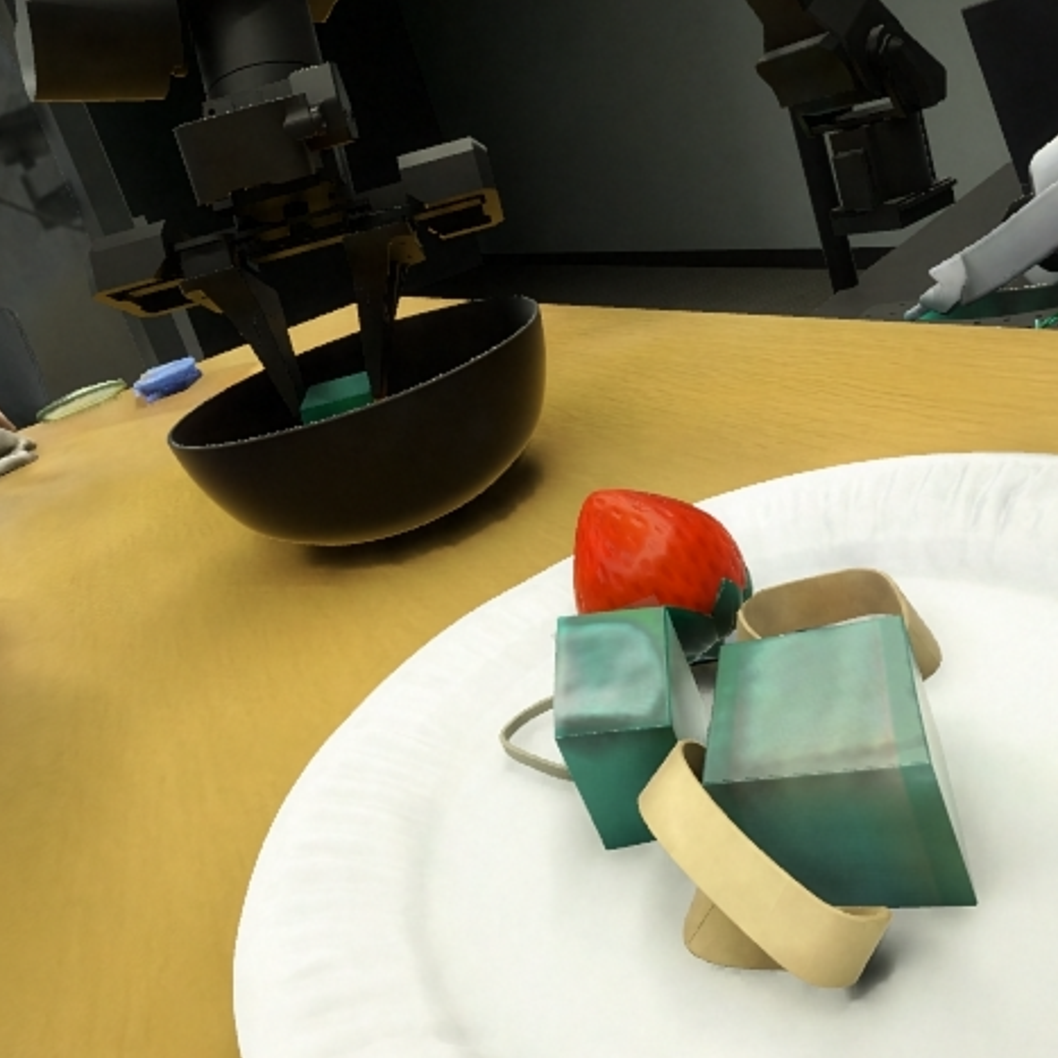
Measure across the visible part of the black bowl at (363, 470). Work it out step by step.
Actual span: about 14.4 cm
Edge pixels: (208, 497), (545, 371)
Span in the image = sqrt((545 - 208)^2 + (497 - 371)^2) = 360 px
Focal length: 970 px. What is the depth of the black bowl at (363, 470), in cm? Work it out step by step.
Depth = focal length * actual span / span in the image = 970 * 14.4 / 360 = 38.8 cm
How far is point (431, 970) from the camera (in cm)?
17.5
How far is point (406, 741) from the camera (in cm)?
23.5
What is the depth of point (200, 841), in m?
0.245
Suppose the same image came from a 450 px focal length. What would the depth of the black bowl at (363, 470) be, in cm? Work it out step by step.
Depth = focal length * actual span / span in the image = 450 * 14.4 / 360 = 18.0 cm
